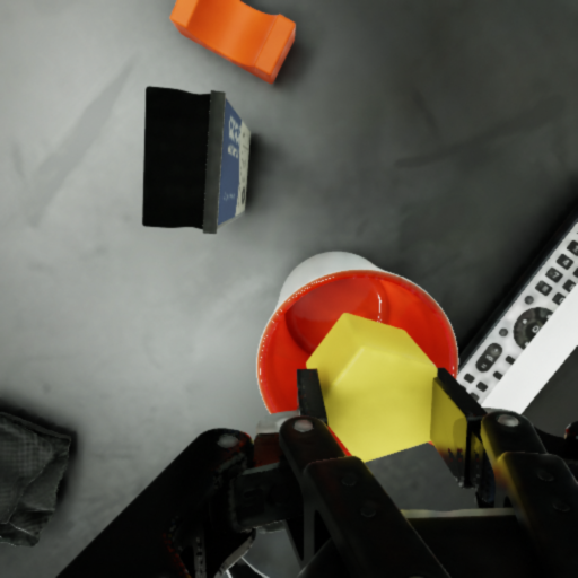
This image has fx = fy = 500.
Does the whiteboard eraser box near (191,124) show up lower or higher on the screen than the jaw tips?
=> The whiteboard eraser box near (191,124) is higher in the image.
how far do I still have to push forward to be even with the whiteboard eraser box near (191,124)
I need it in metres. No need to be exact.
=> It's 0.04 metres.
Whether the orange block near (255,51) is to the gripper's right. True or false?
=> False.
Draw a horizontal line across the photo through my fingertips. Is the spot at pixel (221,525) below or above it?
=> The spot at pixel (221,525) appears below the fingertips in the photo.
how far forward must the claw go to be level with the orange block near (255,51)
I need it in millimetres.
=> It's 141 millimetres.
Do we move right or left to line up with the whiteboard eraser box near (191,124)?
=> Confirmed: left.
